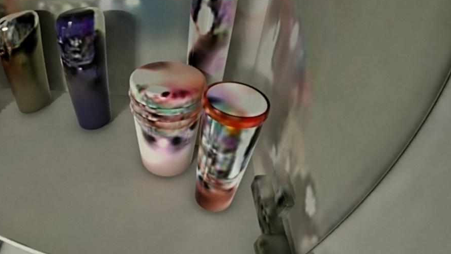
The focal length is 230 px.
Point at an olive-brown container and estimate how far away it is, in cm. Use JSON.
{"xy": [25, 68], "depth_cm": 23.6}
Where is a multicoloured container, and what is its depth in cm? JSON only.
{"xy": [237, 119], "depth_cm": 13.4}
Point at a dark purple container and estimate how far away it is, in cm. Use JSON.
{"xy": [77, 42], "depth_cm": 19.3}
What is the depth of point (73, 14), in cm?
18.1
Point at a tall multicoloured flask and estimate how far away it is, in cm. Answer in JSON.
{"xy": [209, 44], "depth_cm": 19.3}
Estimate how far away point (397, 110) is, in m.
0.07
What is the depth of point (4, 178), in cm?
19.3
